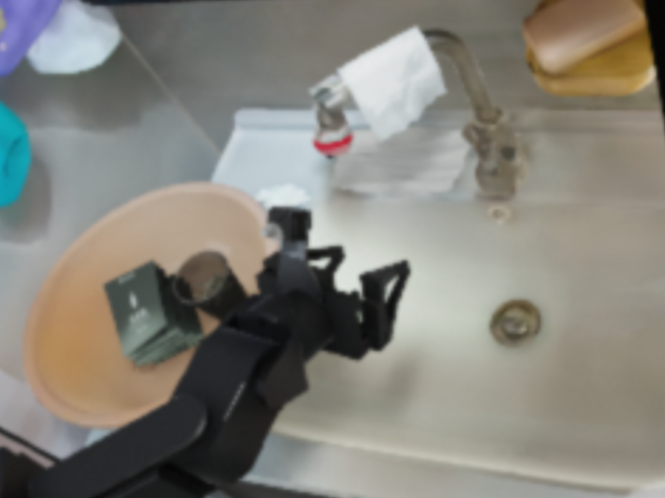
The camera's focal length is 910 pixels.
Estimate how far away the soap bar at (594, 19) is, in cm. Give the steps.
True size ≈ 10.3 cm
Edge pixels: (532, 51), (633, 0)
Size in the image = √((633 - 532)² + (51 - 0)²) = 113 px
Depth = focal length × true size / size in the image = 910 × 10.3 / 113 = 82.9 cm
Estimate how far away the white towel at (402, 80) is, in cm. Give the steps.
True size ≈ 8.4 cm
Edge pixels: (359, 105), (435, 62)
Size in the image = √((435 - 359)² + (105 - 62)²) = 87 px
Depth = focal length × true size / size in the image = 910 × 8.4 / 87 = 87.9 cm
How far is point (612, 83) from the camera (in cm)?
84.7
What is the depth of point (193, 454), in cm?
65.4
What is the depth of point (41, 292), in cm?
102.6
